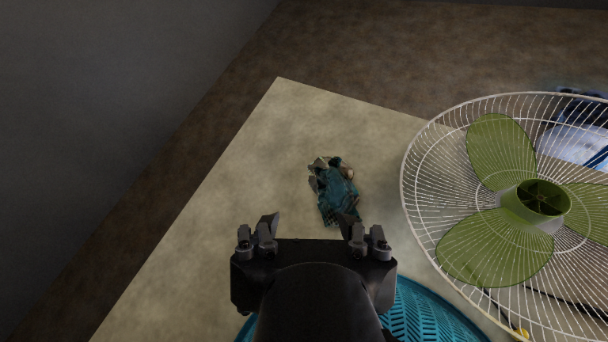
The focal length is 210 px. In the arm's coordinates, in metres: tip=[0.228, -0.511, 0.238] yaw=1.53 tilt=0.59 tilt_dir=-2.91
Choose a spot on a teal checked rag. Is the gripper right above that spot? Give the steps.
Teal checked rag: pixel (332, 184)
Going straight down, the gripper lands at: (323, 239)
Offset right in the picture ≈ 0.026 m
Offset up in the picture ≈ 0.107 m
Picture right, in the arm's axes = (cos(yaw), sin(yaw)) = (cos(1.53), sin(1.53)) = (0.041, 0.999)
Picture up, in the arm's axes = (-sin(yaw), cos(yaw)) = (-0.999, 0.041)
Move = offset right × picture right + offset up × picture up = 0.026 × (0.041, 0.999) + 0.107 × (-0.999, 0.041) = (-0.106, 0.030) m
Goal = tip + move = (0.228, -0.511) + (-0.106, 0.030) = (0.122, -0.481) m
Length of the move = √((-0.106)² + 0.030²) = 0.110 m
Lined up (within 0.02 m)? 0.110 ≥ 0.02, so no
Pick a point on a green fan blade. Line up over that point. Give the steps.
Green fan blade: pixel (516, 249)
Going straight down, the gripper lands at: (323, 239)
Offset right in the picture ≈ 0.301 m
Offset up in the picture ≈ -0.028 m
Picture right, in the arm's axes = (cos(yaw), sin(yaw)) = (cos(1.53), sin(1.53)) = (0.041, 0.999)
Picture up, in the arm's axes = (-sin(yaw), cos(yaw)) = (-0.999, 0.041)
Move = offset right × picture right + offset up × picture up = 0.301 × (0.041, 0.999) + (-0.028) × (-0.999, 0.041) = (0.040, 0.300) m
Goal = tip + move = (0.228, -0.511) + (0.040, 0.300) = (0.268, -0.211) m
Length of the move = √(0.040² + 0.300²) = 0.303 m
Lined up to begin with (within 0.02 m)? 0.303 ≥ 0.02, so no
